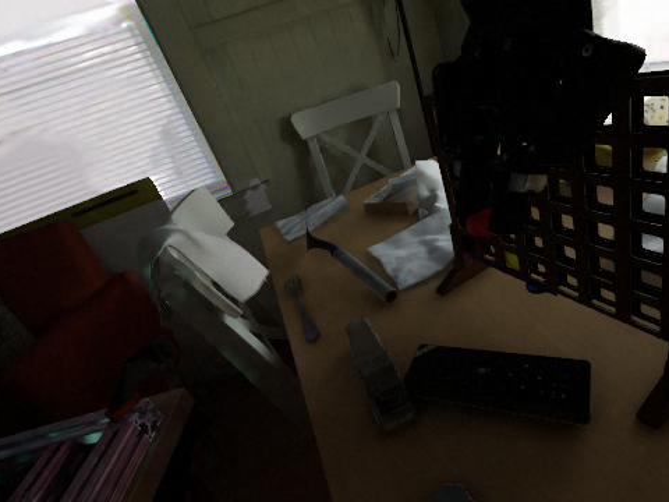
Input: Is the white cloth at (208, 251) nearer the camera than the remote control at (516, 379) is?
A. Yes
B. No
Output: B. No
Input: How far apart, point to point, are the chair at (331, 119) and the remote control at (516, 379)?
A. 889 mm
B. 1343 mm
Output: B. 1343 mm
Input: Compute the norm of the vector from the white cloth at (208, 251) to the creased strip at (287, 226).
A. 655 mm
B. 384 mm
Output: B. 384 mm
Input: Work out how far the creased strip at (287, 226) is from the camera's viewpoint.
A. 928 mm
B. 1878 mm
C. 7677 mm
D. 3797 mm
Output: A. 928 mm
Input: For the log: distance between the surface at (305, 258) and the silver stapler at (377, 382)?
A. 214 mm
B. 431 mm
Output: B. 431 mm
